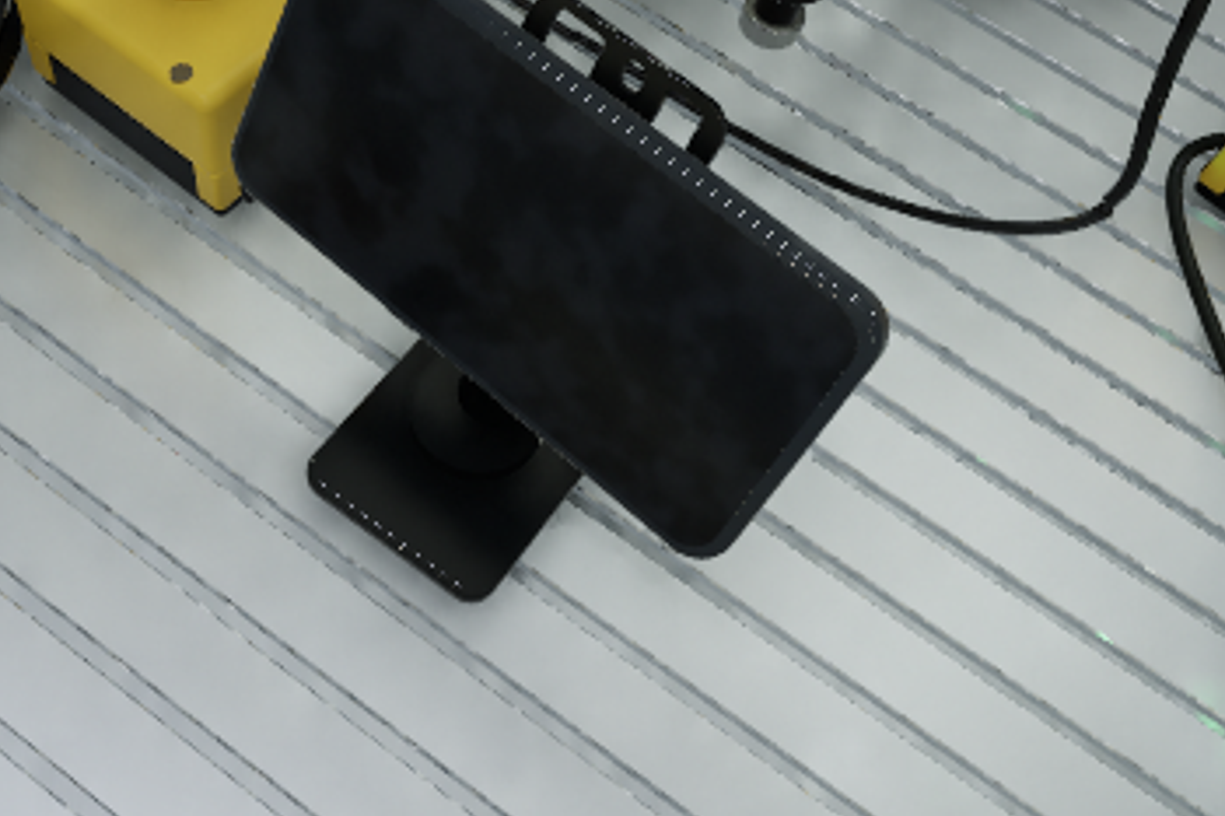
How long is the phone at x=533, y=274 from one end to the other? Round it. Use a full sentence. Along its longest axis, the phone at x=533, y=274 measures 0.15 metres.
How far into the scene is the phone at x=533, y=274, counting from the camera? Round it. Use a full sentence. The scene depth at the phone at x=533, y=274 is 0.28 metres.
